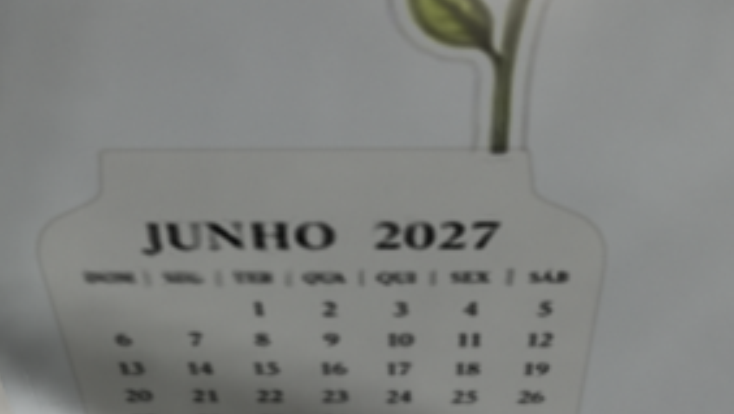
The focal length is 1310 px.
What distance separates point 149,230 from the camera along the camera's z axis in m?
0.16

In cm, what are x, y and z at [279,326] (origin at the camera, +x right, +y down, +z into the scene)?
(-1.2, 1.6, 17.6)

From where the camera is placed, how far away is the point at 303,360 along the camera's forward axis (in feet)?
0.60

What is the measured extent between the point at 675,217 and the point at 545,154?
0.79 inches

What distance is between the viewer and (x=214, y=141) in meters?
0.15

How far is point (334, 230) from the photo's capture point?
161 mm

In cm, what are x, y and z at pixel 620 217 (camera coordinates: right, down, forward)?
(3.1, 0.1, 15.9)

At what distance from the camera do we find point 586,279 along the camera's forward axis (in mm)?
168

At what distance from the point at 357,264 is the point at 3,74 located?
5.0cm

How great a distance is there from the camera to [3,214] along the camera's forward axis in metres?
0.16

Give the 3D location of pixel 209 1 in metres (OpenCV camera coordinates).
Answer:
(-0.016, -0.021, 0.134)

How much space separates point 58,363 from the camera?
183 millimetres

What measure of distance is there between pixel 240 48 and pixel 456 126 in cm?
2.6

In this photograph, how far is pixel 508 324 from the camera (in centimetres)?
17.5

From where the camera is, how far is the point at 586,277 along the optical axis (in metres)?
0.17

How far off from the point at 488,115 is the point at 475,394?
0.182 feet

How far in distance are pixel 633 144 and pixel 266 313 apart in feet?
0.18
